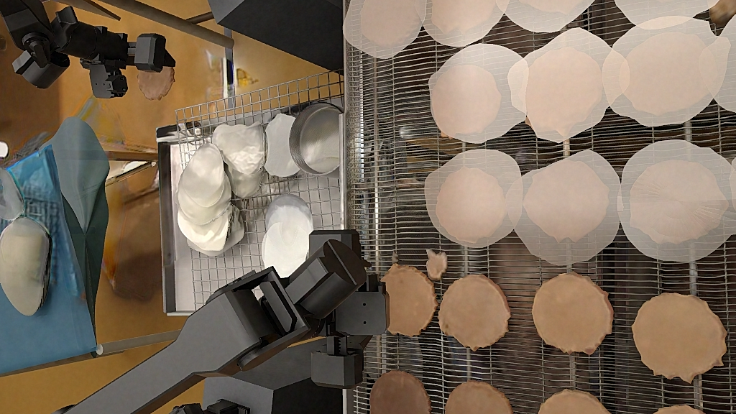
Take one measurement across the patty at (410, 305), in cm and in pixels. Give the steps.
Real size ≈ 9.3 cm
Opposite edges: (405, 265), (415, 334)
Apparent size = sqrt((415 - 405)^2 + (334 - 265)^2) = 70 px
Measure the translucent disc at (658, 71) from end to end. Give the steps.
Real size ≈ 12.2 cm
Opposite edges: (654, 126), (663, 16)
Apparent size = sqrt((663 - 654)^2 + (126 - 16)^2) = 110 px
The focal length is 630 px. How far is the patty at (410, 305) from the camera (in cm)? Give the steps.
Distance from the camera = focal length * real size / apparent size = 630 * 9.3 / 70 = 83.7 cm
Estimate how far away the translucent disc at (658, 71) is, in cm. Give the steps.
Distance from the camera = focal length * real size / apparent size = 630 * 12.2 / 110 = 69.9 cm
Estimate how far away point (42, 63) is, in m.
0.97
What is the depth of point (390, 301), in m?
0.85
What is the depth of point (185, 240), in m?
1.50
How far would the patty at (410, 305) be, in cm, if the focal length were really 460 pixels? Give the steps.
Distance from the camera = focal length * real size / apparent size = 460 * 9.3 / 70 = 61.1 cm
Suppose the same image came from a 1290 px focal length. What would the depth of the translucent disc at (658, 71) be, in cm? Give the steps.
Distance from the camera = focal length * real size / apparent size = 1290 * 12.2 / 110 = 143.1 cm
